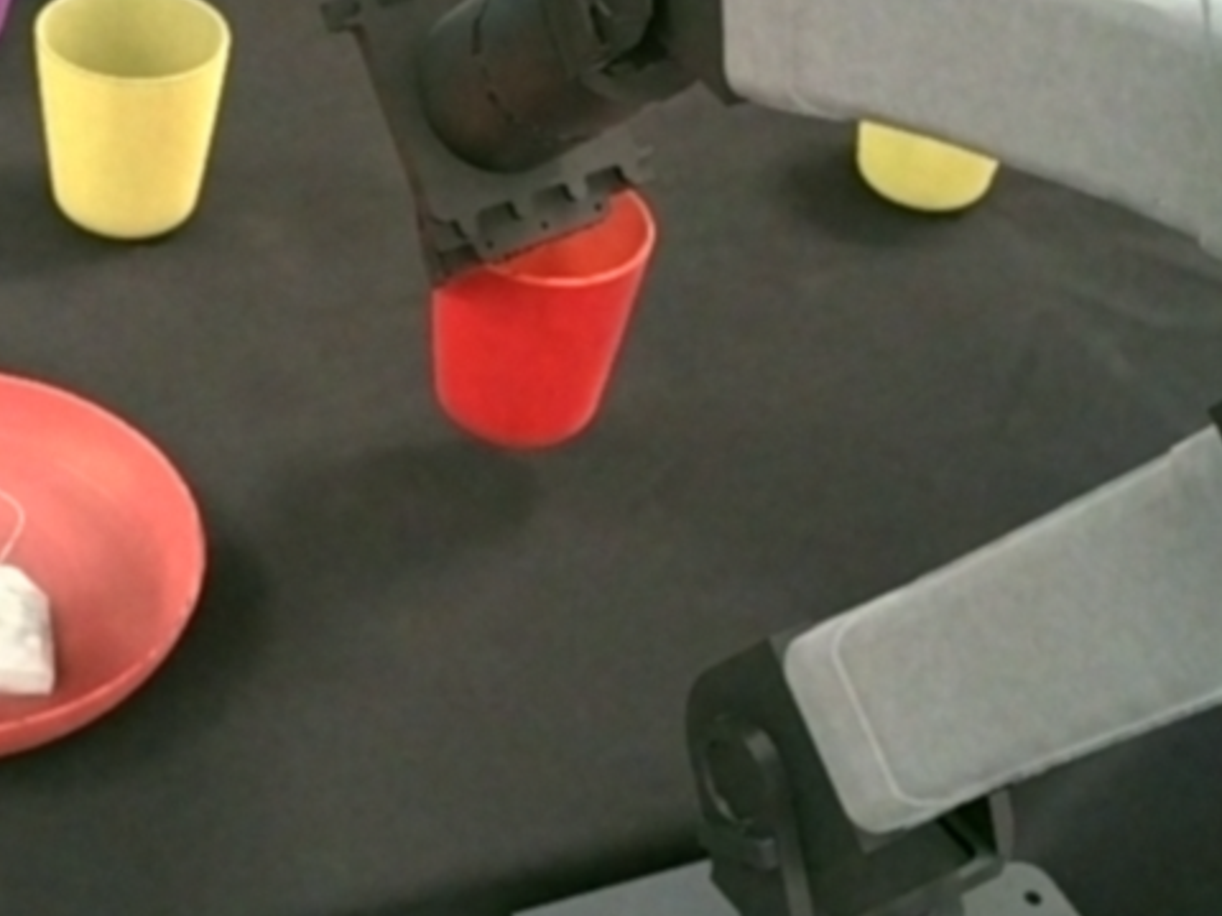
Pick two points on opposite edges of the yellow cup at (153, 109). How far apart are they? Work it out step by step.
Physical span ≈ 6.7 cm
Edge pixels: (43, 109), (214, 109)
Apparent span = 214 - 43 = 171 px
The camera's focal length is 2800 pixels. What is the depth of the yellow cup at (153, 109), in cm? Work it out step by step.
Distance from the camera = focal length × physical span / apparent span = 2800 × 6.7 / 171 = 109.7 cm
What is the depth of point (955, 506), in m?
1.05
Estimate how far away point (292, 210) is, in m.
1.17
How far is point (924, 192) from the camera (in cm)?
120.2
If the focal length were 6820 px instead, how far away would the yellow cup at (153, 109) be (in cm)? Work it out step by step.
Distance from the camera = focal length × physical span / apparent span = 6820 × 6.7 / 171 = 267.2 cm
